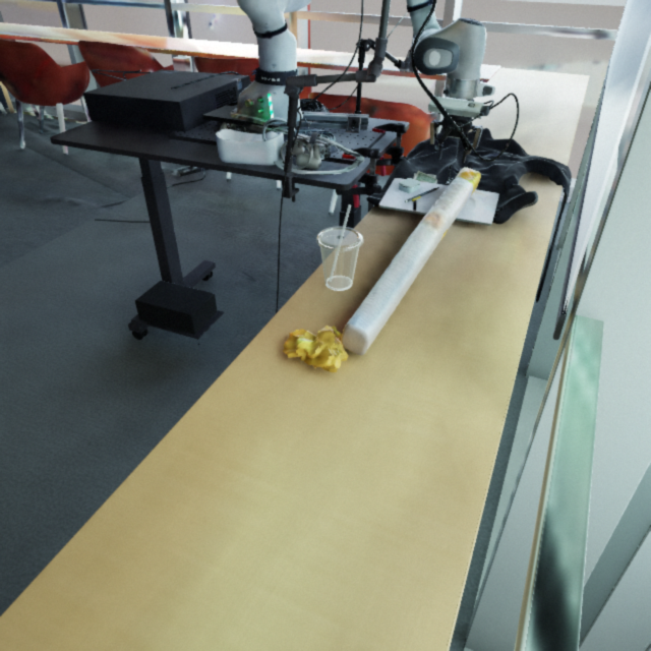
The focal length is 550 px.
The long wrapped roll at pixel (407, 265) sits 1.11 m from the camera.
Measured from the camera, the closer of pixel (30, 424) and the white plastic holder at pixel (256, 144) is the white plastic holder at pixel (256, 144).
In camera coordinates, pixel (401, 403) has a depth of 0.88 m.
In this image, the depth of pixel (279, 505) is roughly 0.72 m.
